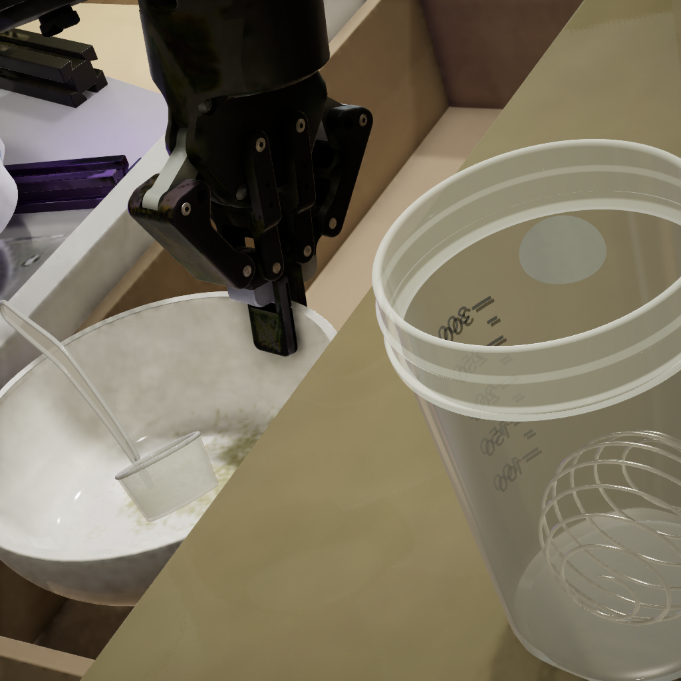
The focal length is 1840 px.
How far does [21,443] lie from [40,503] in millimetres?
28

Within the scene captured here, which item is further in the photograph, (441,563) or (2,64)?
(2,64)

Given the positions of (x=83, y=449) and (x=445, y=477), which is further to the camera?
(x=83, y=449)

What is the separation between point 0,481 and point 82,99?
1.431ft

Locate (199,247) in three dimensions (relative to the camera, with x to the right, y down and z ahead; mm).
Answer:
(-57, -38, 748)

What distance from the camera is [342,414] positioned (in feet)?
2.123

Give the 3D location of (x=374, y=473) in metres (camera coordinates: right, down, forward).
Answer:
(0.011, 0.045, 0.618)

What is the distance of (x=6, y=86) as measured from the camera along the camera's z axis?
1219 mm

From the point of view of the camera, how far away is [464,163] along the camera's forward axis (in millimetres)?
754

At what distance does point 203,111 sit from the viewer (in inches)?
29.19

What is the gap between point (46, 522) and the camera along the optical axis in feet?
2.627

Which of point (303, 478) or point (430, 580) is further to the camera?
point (303, 478)

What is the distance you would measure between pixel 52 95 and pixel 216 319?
40.3 cm

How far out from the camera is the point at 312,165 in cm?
82.0

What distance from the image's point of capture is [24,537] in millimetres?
784

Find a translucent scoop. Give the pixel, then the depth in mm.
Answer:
(146,482), 763 mm

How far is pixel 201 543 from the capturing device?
2.016ft

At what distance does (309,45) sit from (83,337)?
0.593ft
